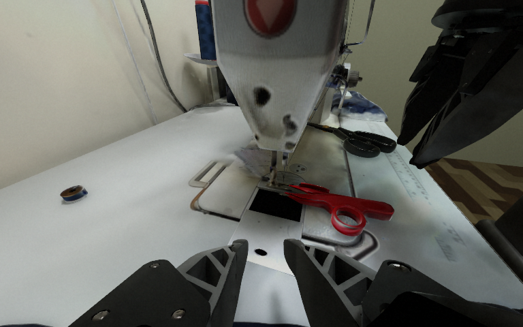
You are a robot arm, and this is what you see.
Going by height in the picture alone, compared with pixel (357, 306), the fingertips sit higher.
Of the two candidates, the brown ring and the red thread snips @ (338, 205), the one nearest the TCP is the red thread snips.
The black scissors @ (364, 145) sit 28 cm from the gripper's fingertips.
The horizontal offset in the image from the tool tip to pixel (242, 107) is 2 cm to the left.
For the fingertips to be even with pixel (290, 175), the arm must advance 14 cm.
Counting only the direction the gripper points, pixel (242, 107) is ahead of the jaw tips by 4 cm.
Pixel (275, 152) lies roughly 11 cm from the fingertips.
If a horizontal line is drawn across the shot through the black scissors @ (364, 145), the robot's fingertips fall below it.
